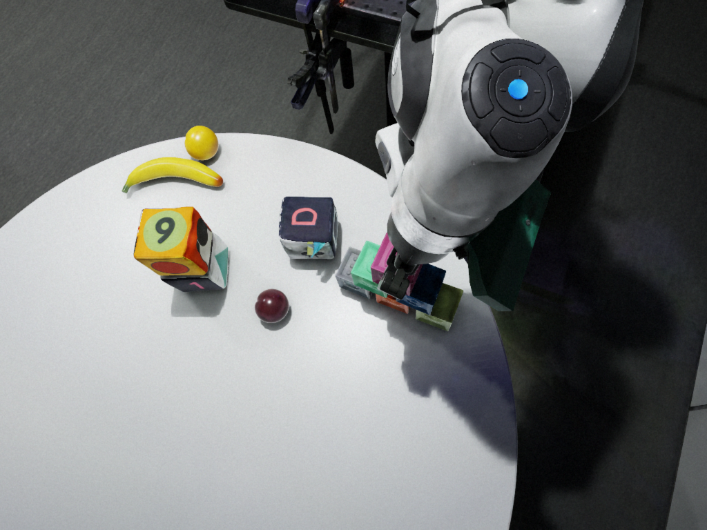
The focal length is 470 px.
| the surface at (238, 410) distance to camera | 28.0 inches |
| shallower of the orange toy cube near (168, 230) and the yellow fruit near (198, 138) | The orange toy cube |
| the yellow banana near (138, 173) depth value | 33.5 inches |
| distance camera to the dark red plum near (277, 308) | 28.4 inches |
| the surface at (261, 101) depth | 73.4 inches |
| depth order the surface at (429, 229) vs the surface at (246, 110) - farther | The surface at (246, 110) |
